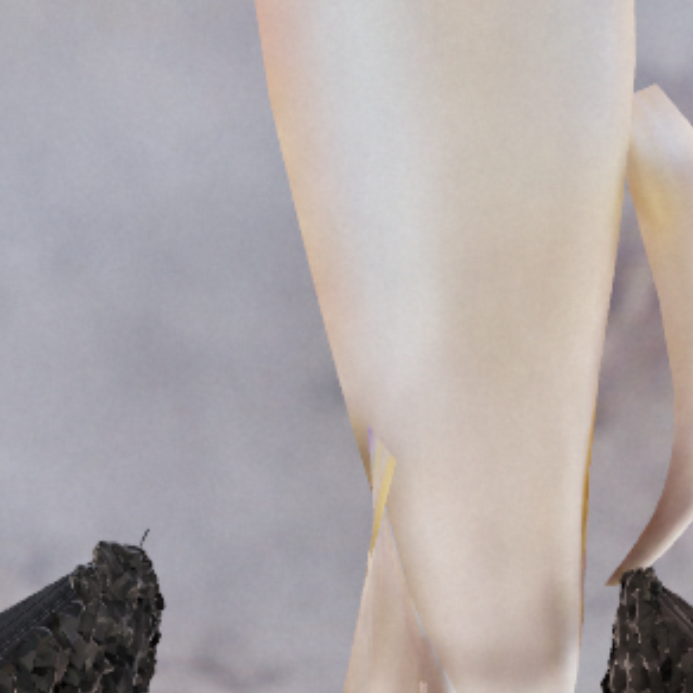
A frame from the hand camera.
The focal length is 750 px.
The range from the camera to point [115, 563] is 3.4 inches.
In camera coordinates, point [468, 494] has a depth of 2.9 inches.
Between point [468, 494] and point [302, 145], the distance is 1.6 inches.
The camera sees point [468, 442] at a depth of 2.8 inches.
Comparing point [302, 145] with point [58, 599], the nearer to the camera is point [302, 145].
Point [542, 293] lies at roughly 2.4 inches from the camera.
Relative to the camera, point [513, 435] sits at a depth of 2.7 inches.
